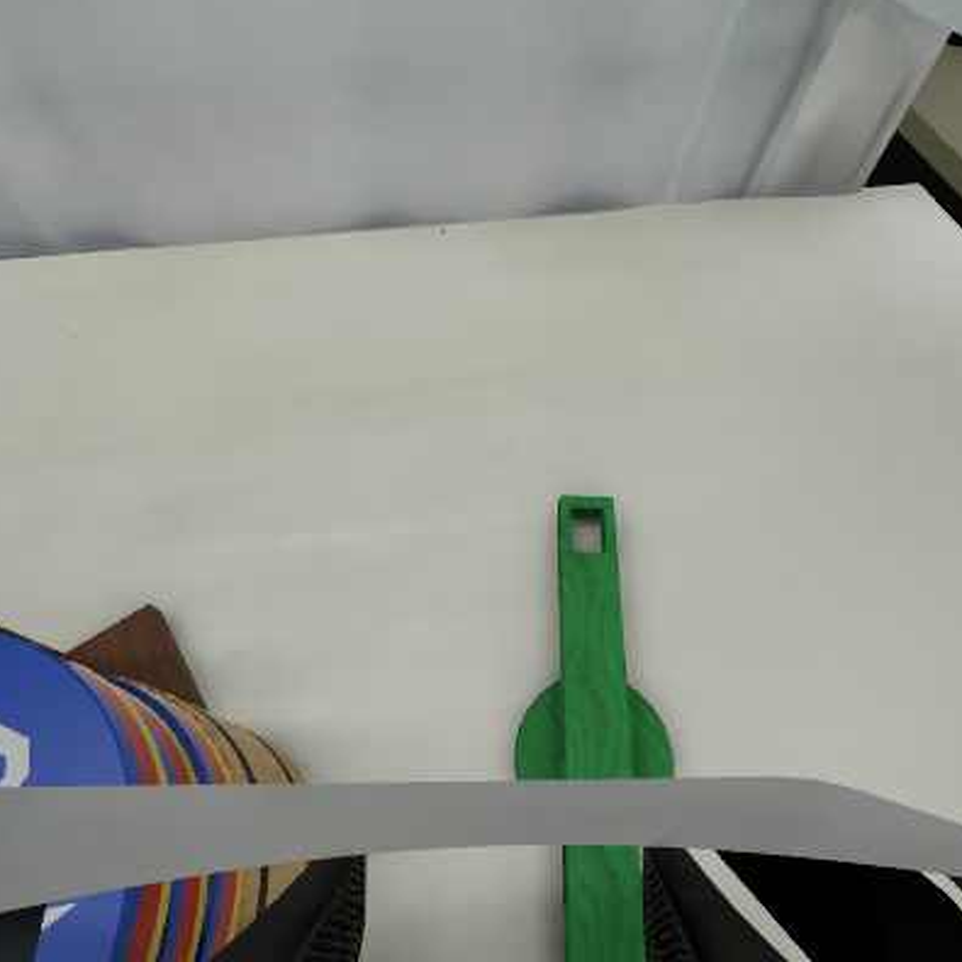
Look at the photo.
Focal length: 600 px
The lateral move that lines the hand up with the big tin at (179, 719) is 9.9 cm to the left.
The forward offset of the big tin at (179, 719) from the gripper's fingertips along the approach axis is 5.8 cm.
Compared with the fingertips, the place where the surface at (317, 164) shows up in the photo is higher.
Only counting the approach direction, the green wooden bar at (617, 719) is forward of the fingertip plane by 14.5 cm.
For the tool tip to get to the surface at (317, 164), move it 14.6 cm to the left, 27.9 cm up and 31.7 cm forward.
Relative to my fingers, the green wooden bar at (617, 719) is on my right.
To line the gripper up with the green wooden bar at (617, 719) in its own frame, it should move 4.5 cm to the right and 4.1 cm down.
